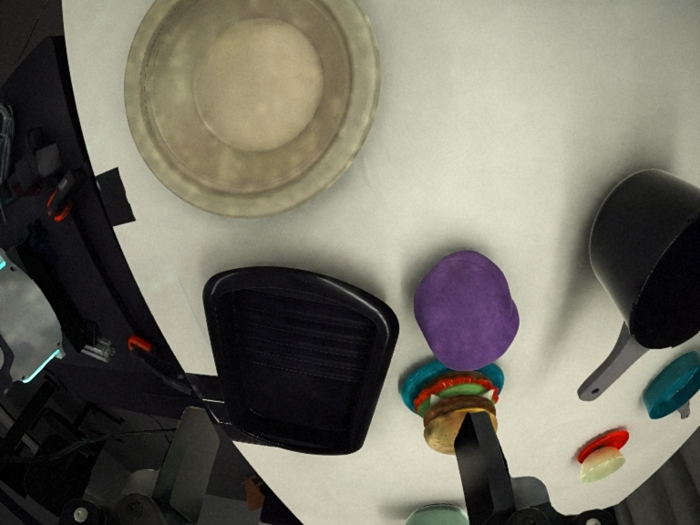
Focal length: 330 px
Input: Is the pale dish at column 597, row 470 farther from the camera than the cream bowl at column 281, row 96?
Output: Yes.
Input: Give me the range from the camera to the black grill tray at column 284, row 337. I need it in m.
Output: 0.29 m.
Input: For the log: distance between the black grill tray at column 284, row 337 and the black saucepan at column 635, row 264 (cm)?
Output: 27 cm.
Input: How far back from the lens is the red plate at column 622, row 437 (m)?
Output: 0.34 m.
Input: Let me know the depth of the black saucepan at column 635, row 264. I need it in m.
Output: 0.14 m.
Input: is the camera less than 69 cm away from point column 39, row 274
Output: Yes.
